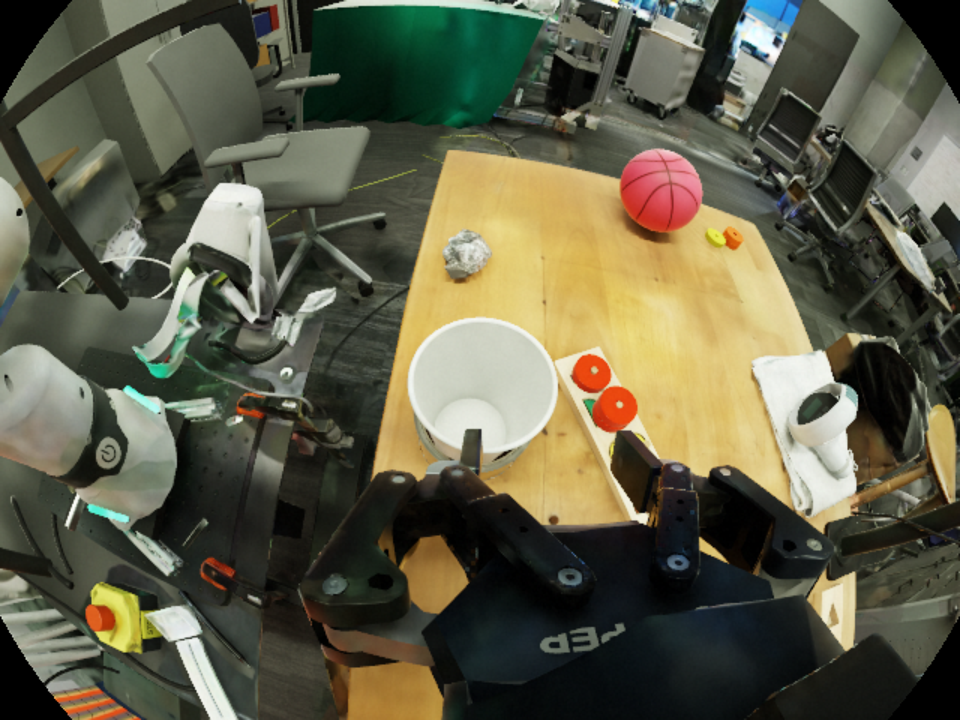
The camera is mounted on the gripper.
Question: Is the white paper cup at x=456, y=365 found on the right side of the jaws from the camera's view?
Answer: no

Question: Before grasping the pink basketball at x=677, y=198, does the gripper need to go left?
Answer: no

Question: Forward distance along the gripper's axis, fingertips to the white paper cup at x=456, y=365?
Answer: approx. 110 mm

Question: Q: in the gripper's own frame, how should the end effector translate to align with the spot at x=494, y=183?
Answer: 12 mm to the left; 206 mm up

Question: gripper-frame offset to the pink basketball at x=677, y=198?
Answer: 216 mm to the right; 182 mm up; 277 mm forward

